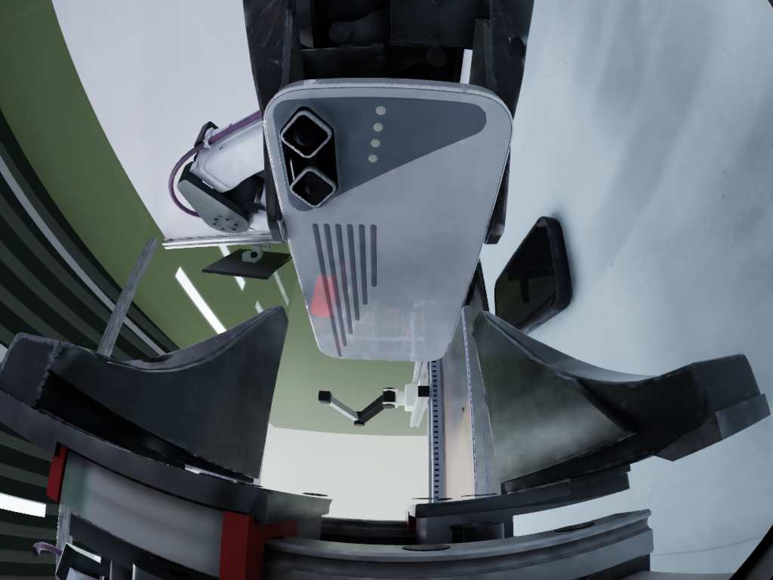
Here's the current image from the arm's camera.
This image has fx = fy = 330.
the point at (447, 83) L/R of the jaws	right
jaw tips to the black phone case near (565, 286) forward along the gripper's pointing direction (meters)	0.049
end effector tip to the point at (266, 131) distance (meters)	0.086
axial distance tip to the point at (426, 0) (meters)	0.082
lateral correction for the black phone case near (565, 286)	right
